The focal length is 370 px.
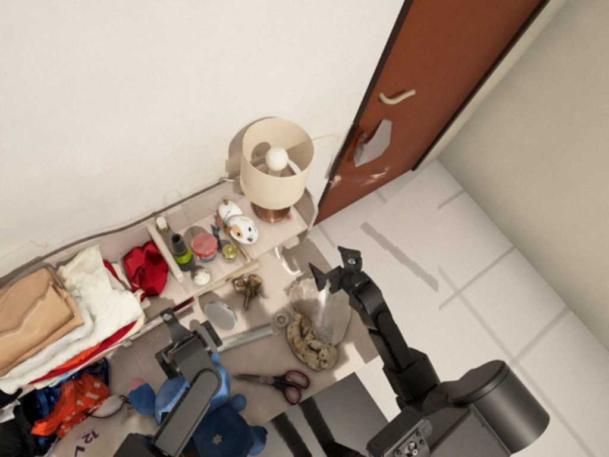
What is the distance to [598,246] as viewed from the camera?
6.107ft

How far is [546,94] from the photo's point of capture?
1727 mm

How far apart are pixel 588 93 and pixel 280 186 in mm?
1532

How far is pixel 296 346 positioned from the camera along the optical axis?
108.5 cm

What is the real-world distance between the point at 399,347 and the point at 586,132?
1450mm

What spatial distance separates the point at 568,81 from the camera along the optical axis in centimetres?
162.8

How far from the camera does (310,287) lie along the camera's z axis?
1.129 metres

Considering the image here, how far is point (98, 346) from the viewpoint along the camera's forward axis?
0.845 m

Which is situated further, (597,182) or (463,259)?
(463,259)

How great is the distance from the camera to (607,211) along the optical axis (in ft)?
5.737

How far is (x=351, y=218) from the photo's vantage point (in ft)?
7.139

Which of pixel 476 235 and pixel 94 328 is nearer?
pixel 94 328

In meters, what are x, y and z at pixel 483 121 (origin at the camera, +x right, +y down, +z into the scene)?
(0.983, -0.590, 2.057)

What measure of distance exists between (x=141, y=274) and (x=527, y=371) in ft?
6.545

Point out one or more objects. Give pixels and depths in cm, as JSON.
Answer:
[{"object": "folded white cloth", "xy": [107, 306], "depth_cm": 82.4}, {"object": "orange printed cloth", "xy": [78, 400], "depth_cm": 91.6}, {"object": "crumpled red cloth", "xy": [140, 263], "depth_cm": 95.7}, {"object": "table lamp", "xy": [289, 144], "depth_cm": 97.1}, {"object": "folded tan cloth", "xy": [77, 324], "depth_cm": 75.5}]

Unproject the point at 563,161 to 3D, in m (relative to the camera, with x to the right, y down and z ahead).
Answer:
(1.251, -0.323, 1.805)

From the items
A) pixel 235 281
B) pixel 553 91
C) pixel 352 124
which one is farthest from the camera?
pixel 553 91

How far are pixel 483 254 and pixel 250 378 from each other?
1721 mm
